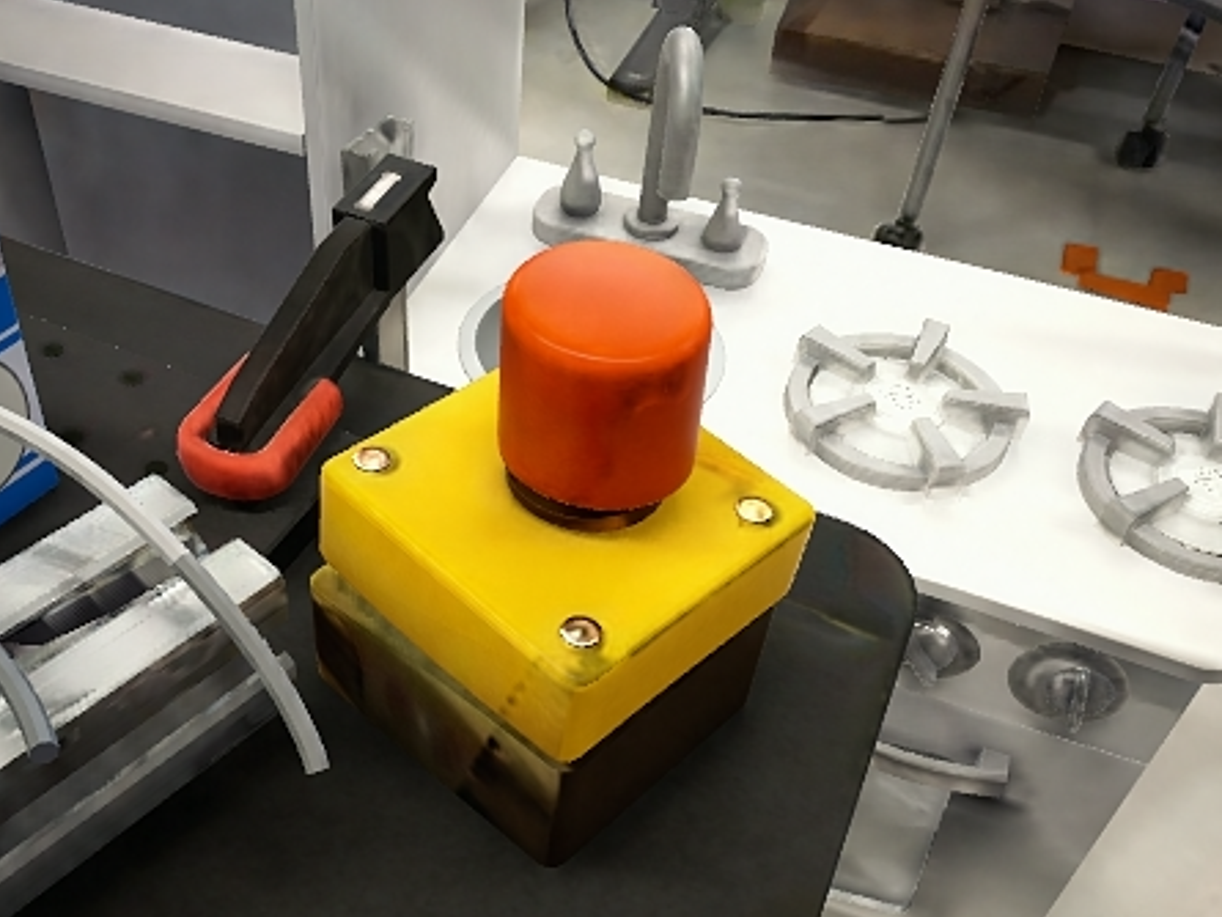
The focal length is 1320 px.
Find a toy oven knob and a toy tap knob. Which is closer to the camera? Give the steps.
Toy oven knob: pixel (1088, 690), depth ≈ 70.0 cm
Toy tap knob: pixel (578, 179), depth ≈ 86.5 cm
Depths: 70.0 < 86.5
Answer: toy oven knob
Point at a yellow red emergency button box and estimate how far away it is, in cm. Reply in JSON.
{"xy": [512, 621], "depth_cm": 23.6}
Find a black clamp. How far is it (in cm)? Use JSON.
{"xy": [369, 248], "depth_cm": 34.5}
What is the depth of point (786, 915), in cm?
26.9
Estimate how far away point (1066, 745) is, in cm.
74.1
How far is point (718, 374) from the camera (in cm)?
79.6
